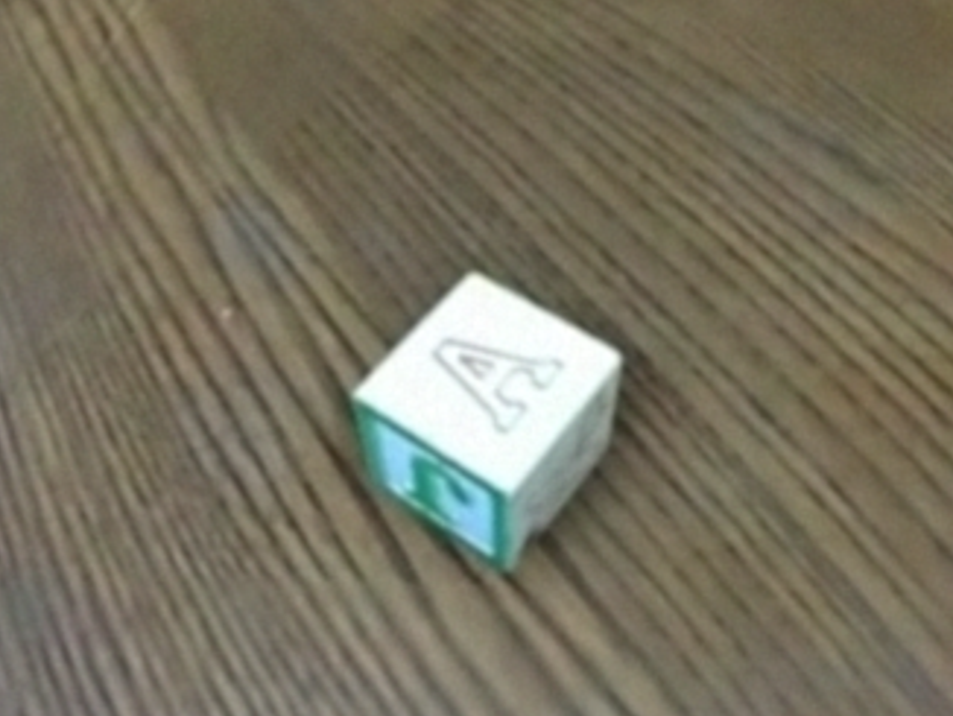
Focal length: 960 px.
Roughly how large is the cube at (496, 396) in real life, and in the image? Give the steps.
True span ≈ 4.1 cm
Endpoints: (415, 514), (553, 315)
Span in the image = sqrt((553 - 415)^2 + (514 - 315)^2) = 242 px
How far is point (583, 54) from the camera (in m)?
0.237
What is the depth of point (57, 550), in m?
0.160
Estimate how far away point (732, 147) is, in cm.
21.9
